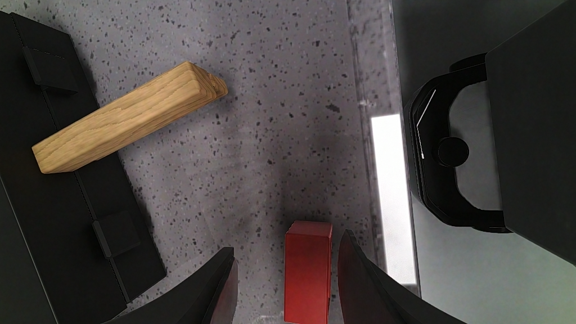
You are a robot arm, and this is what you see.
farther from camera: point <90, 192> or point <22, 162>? Point <90, 192>.
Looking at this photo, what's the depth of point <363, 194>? Approx. 14.5 centimetres.
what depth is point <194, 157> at Approx. 16.3 centimetres.
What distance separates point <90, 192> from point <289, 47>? Approx. 12.5 centimetres.
